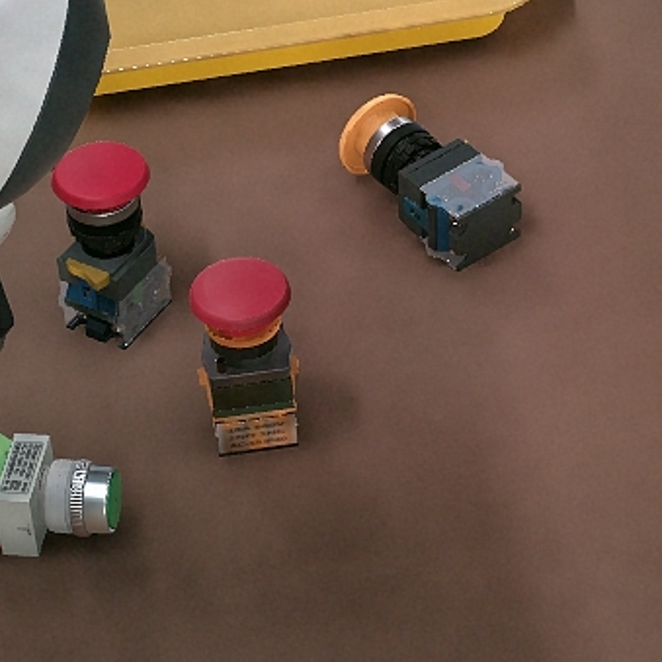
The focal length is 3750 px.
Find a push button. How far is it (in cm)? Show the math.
Position in the image: (32, 496)
Endpoints: (30, 556), (37, 435)
Apparent size = √((37 − 30)² + (556 − 435)²) = 121 px
Actual size ≈ 4.6 cm
Distance from the camera = focal length × actual size ÷ apparent size = 3750 × 4.6 ÷ 121 = 142.6 cm
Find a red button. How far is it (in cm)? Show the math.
Position in the image: (252, 344)
Endpoints: (201, 360), (291, 349)
Apparent size = √((291 − 201)² + (360 − 349)²) = 91 px
Actual size ≈ 3.5 cm
Distance from the camera = focal length × actual size ÷ apparent size = 3750 × 3.5 ÷ 91 = 144.2 cm
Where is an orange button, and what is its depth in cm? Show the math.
Position in the image: (389, 139)
Endpoints: (364, 105), (501, 245)
Apparent size = √((501 − 364)² + (245 − 105)²) = 196 px
Actual size ≈ 8.3 cm
Distance from the camera = focal length × actual size ÷ apparent size = 3750 × 8.3 ÷ 196 = 158.8 cm
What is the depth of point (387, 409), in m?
1.476
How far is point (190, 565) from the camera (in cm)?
141.7
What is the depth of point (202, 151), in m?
1.602
